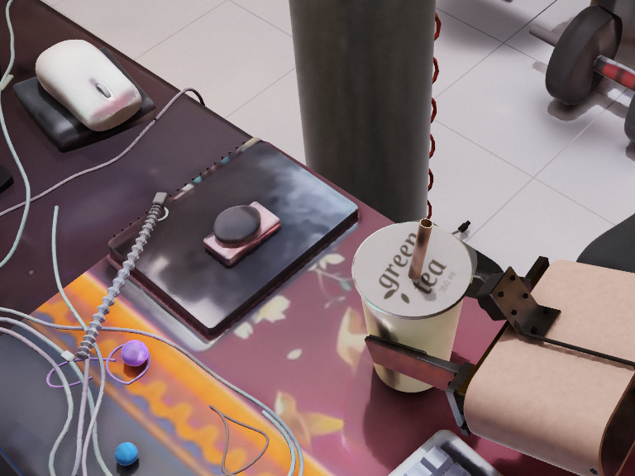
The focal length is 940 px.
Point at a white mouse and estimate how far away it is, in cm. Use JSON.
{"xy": [94, 73], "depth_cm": 88.3}
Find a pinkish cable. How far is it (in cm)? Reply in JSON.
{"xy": [202, 102], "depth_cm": 98.7}
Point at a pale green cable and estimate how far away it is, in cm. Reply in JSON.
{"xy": [6, 76], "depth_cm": 93.1}
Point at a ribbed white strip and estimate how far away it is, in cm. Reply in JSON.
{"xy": [134, 259], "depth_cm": 79.0}
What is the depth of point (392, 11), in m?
1.047
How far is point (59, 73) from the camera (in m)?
0.882
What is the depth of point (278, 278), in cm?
79.5
